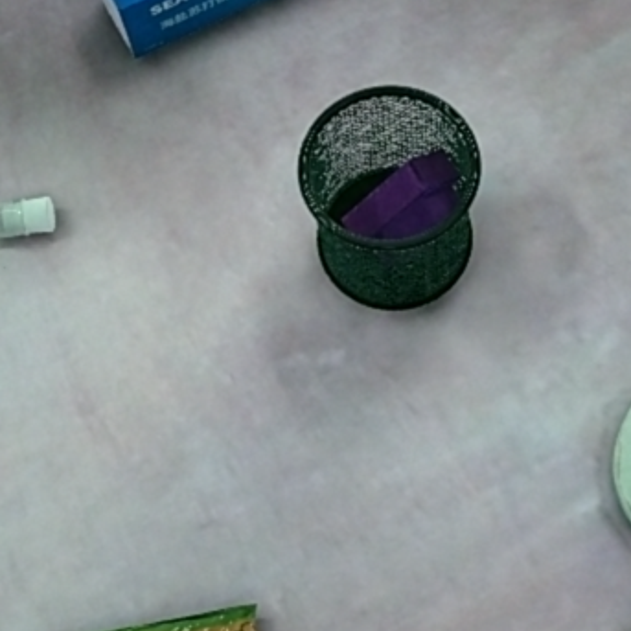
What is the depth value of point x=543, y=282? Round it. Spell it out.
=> eighty-two centimetres
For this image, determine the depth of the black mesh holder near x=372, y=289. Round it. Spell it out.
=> eighty centimetres
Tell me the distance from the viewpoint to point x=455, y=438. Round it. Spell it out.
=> eighty centimetres
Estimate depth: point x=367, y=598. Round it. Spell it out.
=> seventy-seven centimetres
